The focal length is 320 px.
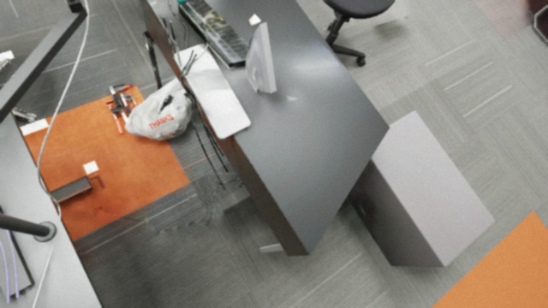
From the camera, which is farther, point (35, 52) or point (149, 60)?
point (149, 60)

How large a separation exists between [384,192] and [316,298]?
62.8cm

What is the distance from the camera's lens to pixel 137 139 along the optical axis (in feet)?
5.276

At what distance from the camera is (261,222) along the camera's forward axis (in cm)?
162.2

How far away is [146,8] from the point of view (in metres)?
1.064

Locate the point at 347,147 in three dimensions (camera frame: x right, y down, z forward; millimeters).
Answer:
(235, -21, 1013)

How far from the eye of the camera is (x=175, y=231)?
151.1 centimetres

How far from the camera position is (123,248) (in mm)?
1435

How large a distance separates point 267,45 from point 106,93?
46.51 inches

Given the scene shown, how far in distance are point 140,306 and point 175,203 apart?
469mm

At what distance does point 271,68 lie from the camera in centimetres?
87.5

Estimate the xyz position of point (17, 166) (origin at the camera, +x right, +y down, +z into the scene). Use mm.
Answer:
(-632, 31, 779)

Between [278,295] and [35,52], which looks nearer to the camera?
[35,52]

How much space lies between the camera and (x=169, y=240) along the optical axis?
58.68 inches

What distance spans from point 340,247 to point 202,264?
2.346 feet

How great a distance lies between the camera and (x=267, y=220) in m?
1.080

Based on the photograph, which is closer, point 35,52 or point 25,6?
point 35,52

